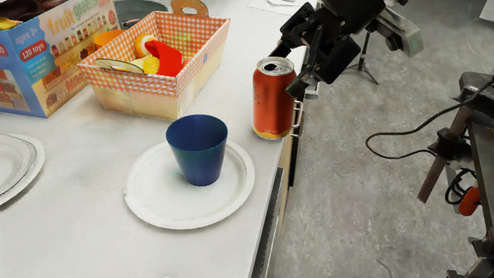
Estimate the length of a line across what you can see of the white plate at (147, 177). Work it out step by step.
Physical span ~ 17.6 cm
Edges: (123, 185), (253, 184)
Span in the image = sqrt((253 - 123)**2 + (185 - 184)**2) = 130 px
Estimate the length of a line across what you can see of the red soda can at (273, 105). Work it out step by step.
Physical span ~ 12.9 cm
Edges: (272, 139), (275, 56)
Span in the image = sqrt((275 - 272)**2 + (139 - 56)**2) = 83 px
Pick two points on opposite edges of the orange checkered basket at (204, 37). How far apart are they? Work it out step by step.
Physical span ~ 30.0 cm
Edges: (104, 107), (230, 20)
Span in the image = sqrt((230 - 104)**2 + (107 - 20)**2) = 153 px
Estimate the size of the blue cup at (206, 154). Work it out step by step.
Physical span ~ 9.8 cm
Edges: (188, 115), (217, 179)
Span in the image = sqrt((217 - 188)**2 + (179 - 115)**2) = 70 px
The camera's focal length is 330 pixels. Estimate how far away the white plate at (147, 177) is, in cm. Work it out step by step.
Depth = focal length * physical span / span in the image = 330 * 17.6 / 130 = 44.7 cm
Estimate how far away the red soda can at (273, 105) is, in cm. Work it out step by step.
Depth = focal length * physical span / span in the image = 330 * 12.9 / 83 = 51.3 cm
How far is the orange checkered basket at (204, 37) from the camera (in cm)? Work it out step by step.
Depth = focal length * physical span / span in the image = 330 * 30.0 / 153 = 64.7 cm
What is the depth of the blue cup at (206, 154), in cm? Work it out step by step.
Depth = focal length * physical span / span in the image = 330 * 9.8 / 70 = 46.2 cm
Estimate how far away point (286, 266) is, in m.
1.299
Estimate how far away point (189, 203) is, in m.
0.440
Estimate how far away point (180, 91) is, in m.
0.537
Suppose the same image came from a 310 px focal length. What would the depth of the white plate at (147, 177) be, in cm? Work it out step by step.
Depth = focal length * physical span / span in the image = 310 * 17.6 / 130 = 42.0 cm
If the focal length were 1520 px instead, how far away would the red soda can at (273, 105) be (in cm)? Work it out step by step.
Depth = focal length * physical span / span in the image = 1520 * 12.9 / 83 = 236.2 cm
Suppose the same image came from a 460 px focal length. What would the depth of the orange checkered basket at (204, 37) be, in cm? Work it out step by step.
Depth = focal length * physical span / span in the image = 460 * 30.0 / 153 = 90.2 cm
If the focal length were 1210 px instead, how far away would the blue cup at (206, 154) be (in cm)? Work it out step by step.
Depth = focal length * physical span / span in the image = 1210 * 9.8 / 70 = 169.4 cm
